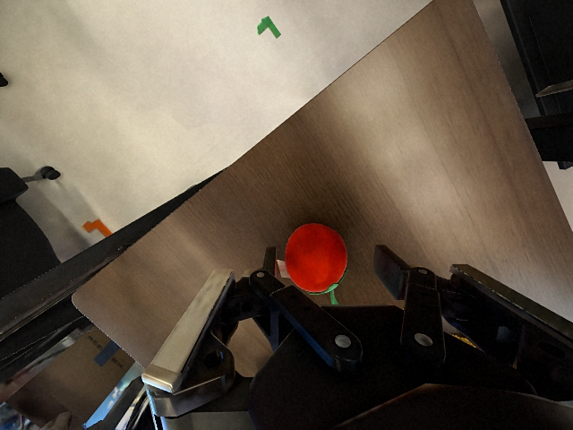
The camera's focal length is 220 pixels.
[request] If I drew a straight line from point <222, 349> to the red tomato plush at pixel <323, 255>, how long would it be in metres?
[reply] 0.096 m
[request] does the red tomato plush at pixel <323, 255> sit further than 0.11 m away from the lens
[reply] yes
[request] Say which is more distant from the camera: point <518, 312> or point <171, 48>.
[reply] point <171, 48>
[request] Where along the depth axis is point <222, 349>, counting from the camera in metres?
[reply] 0.070 m
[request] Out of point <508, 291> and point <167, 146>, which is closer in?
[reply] point <508, 291>
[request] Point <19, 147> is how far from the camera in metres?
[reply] 0.944 m
